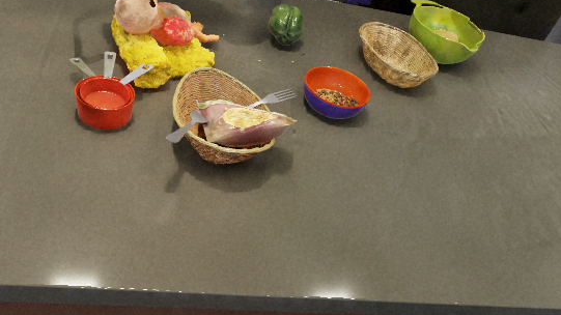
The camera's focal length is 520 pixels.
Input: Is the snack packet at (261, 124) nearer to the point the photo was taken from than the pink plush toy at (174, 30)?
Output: Yes.
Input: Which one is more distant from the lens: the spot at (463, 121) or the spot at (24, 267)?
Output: My answer is the spot at (463, 121).
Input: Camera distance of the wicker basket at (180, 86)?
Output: 90 cm.
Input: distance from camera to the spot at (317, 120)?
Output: 104 cm from the camera.
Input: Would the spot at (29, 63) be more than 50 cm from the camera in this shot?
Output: Yes.
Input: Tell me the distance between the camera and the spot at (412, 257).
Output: It's roughly 82 cm from the lens.
